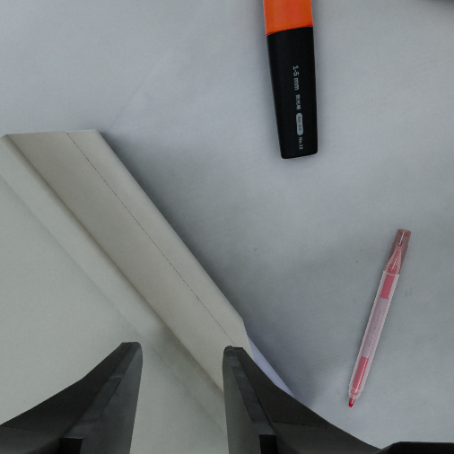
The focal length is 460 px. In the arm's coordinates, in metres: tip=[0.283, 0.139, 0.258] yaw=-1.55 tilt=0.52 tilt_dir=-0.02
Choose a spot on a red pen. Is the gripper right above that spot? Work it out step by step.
Red pen: pixel (372, 335)
Where the gripper would land: (183, 221)
Offset right in the image ≈ 0.143 m
Offset up in the image ≈ -0.081 m
Image right, in the arm's axes = (cos(yaw), sin(yaw)) = (cos(-1.55), sin(-1.55)) = (0.021, -1.000)
Image up, in the arm's axes = (-sin(yaw), cos(yaw)) = (1.000, 0.021)
Move = offset right × image right + offset up × image up = 0.143 × (0.021, -1.000) + (-0.081) × (1.000, 0.021) = (-0.078, -0.145) m
Target = tip + move = (0.283, 0.139) + (-0.078, -0.145) = (0.205, -0.006) m
Distance to move = √((-0.078)² + (-0.145)²) = 0.165 m
Lined up (within 0.02 m)? 0.165 ≥ 0.02, so no
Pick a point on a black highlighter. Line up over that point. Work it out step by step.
Black highlighter: pixel (300, 70)
Where the gripper would land: (183, 221)
Offset right in the image ≈ 0.069 m
Offset up in the image ≈ 0.097 m
Image right, in the arm's axes = (cos(yaw), sin(yaw)) = (cos(-1.55), sin(-1.55)) = (0.021, -1.000)
Image up, in the arm's axes = (-sin(yaw), cos(yaw)) = (1.000, 0.021)
Move = offset right × image right + offset up × image up = 0.069 × (0.021, -1.000) + 0.097 × (1.000, 0.021) = (0.098, -0.067) m
Target = tip + move = (0.283, 0.139) + (0.098, -0.067) = (0.381, 0.072) m
Distance to move = √(0.098² + (-0.067)²) = 0.119 m
Already lined up (within 0.02 m)? 0.119 ≥ 0.02, so no
